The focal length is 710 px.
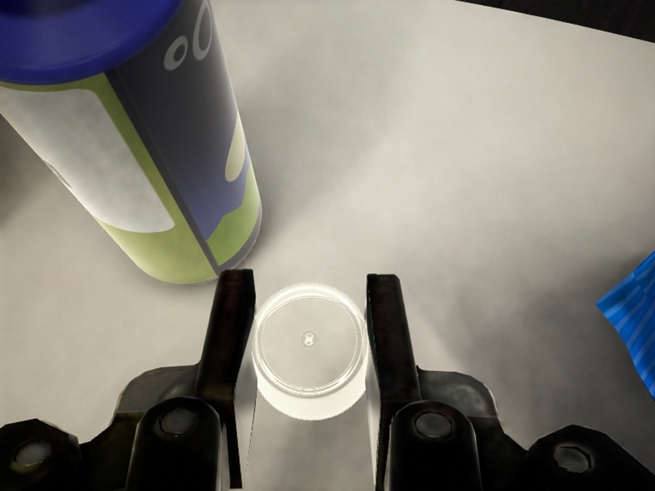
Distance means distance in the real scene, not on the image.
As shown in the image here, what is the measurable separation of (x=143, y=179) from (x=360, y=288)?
10.6 cm

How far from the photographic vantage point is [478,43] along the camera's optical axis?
280mm

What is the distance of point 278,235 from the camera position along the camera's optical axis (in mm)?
254

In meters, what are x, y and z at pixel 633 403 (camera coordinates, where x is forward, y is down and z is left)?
(0.235, 0.053, -0.102)

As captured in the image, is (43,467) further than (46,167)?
No

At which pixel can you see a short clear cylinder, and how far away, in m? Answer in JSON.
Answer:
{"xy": [307, 337], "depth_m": 0.124}

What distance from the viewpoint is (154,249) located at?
207 mm

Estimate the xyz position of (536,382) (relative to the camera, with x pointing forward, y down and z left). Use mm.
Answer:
(238, 46, -70)

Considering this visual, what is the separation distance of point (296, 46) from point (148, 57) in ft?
0.53

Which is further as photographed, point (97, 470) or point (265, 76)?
point (265, 76)

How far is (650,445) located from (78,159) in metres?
0.20

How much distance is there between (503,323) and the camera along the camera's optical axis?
24.4 cm

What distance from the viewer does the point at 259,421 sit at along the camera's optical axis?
234mm

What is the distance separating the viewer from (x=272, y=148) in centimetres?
26.5

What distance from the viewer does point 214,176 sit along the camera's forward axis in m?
0.18

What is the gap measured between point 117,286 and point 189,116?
0.374ft

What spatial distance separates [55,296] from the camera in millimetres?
247

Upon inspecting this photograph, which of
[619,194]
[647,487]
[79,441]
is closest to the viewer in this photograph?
[647,487]
